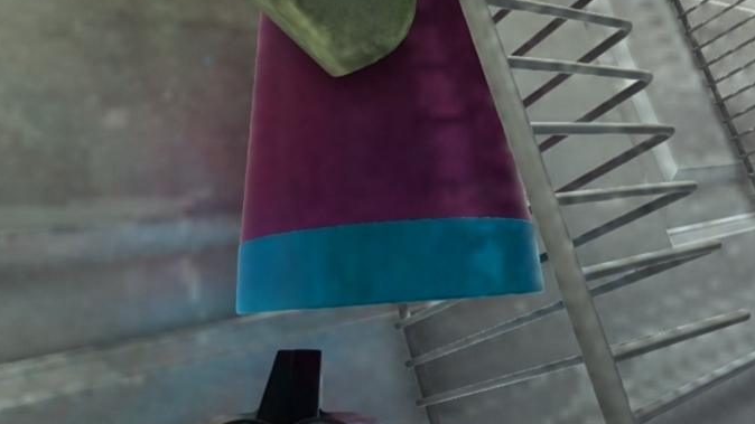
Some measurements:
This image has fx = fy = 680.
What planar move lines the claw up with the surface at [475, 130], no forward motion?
The move is 3.9 cm to the right and 5.8 cm up.

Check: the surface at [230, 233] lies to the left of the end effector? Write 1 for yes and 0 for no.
1

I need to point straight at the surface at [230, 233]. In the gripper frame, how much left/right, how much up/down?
Aligning the claw with the surface at [230, 233] in the tool frame takes 2.9 cm to the left and 2.2 cm up.

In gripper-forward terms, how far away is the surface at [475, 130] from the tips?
1.0 cm from the fingertips.

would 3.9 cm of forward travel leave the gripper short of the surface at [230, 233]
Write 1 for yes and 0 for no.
1

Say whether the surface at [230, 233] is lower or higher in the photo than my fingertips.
The surface at [230, 233] is higher in the photo.

